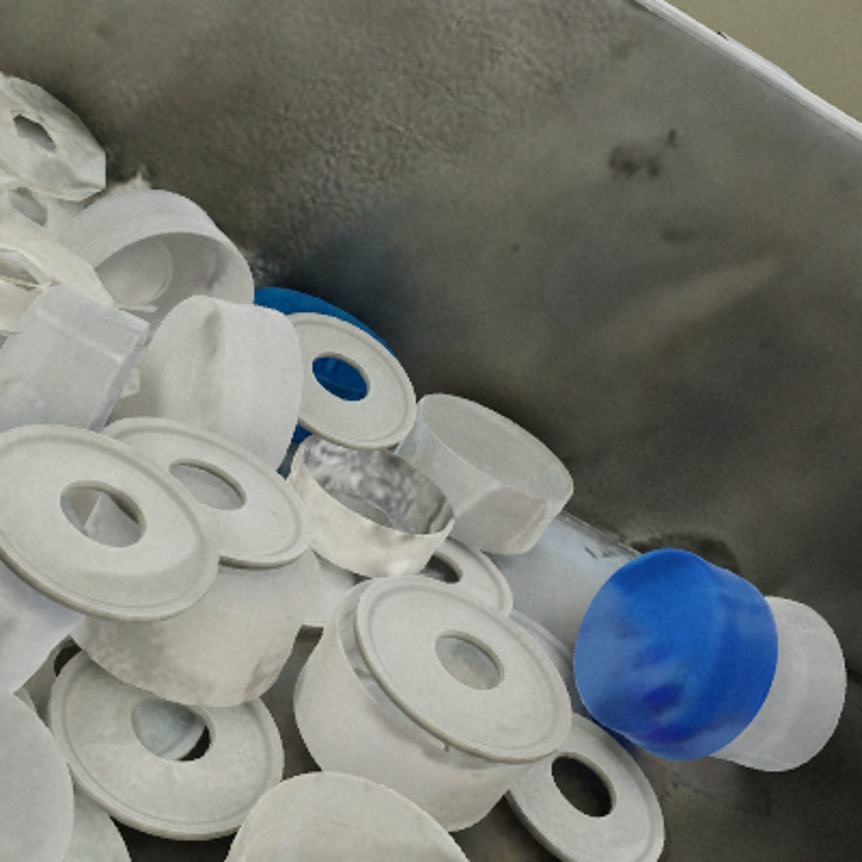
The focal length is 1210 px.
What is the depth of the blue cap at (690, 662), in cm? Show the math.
Real size ~ 5.9 cm
Opposite edges: (586, 610), (764, 699)
Apparent size = sqrt((764 - 586)**2 + (699 - 610)**2) = 199 px
Distance = focal length * real size / apparent size = 1210 * 5.9 / 199 = 35.9 cm
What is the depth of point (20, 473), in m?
0.246
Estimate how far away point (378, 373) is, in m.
0.396
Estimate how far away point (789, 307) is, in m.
0.418
